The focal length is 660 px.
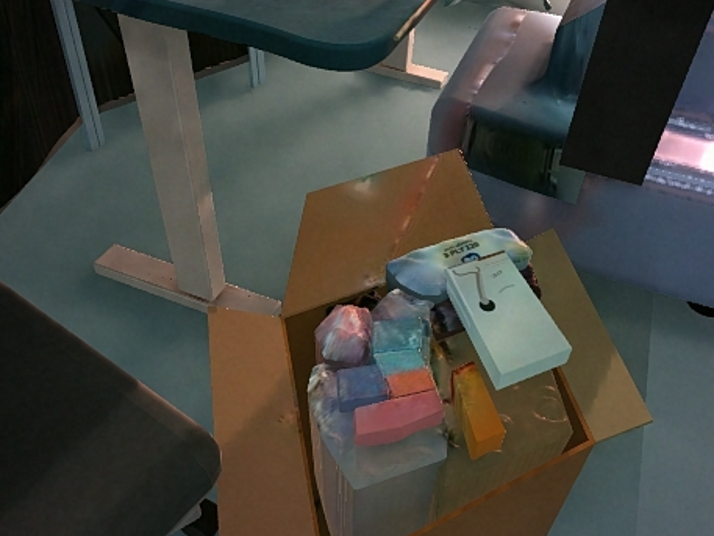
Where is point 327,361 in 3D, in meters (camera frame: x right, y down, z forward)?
(-0.037, 0.118, 0.831)

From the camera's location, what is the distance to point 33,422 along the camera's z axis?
628 millimetres

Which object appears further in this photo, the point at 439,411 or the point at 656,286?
the point at 656,286

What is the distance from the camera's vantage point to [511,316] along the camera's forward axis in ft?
2.747

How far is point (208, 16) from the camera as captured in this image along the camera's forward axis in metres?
0.704

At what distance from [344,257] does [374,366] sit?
0.708 feet

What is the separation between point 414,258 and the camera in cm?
93.2

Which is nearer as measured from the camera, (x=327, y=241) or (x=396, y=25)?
(x=396, y=25)

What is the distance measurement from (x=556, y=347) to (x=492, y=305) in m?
0.099

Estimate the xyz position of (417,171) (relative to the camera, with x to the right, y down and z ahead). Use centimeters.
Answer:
(10.1, -16.0, 107.7)

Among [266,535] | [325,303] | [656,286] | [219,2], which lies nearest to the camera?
[266,535]

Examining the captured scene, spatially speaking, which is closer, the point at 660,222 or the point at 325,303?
the point at 325,303

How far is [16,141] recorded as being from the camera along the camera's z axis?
137.2cm

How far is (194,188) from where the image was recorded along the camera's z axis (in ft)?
3.664

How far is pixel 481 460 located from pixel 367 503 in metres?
0.141

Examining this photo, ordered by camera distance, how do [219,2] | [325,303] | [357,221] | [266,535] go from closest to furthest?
[266,535]
[219,2]
[325,303]
[357,221]

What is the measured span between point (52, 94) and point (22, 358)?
1.011 meters

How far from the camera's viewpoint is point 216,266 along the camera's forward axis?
1274 mm

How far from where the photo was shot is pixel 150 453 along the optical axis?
607 mm

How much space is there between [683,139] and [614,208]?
0.584 feet

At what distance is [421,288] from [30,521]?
52.3cm

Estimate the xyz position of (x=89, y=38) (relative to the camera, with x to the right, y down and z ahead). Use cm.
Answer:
(-62.2, -53.6, 156.4)

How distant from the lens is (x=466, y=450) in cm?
76.7
